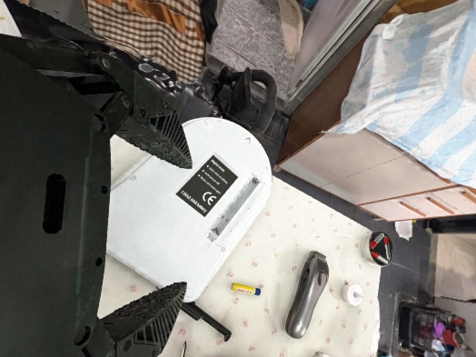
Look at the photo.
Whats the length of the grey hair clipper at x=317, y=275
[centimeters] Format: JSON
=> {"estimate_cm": 13.3}
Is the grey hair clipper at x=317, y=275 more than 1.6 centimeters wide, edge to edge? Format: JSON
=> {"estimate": true}
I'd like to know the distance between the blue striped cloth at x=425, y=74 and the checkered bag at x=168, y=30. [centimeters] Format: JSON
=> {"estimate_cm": 99.3}
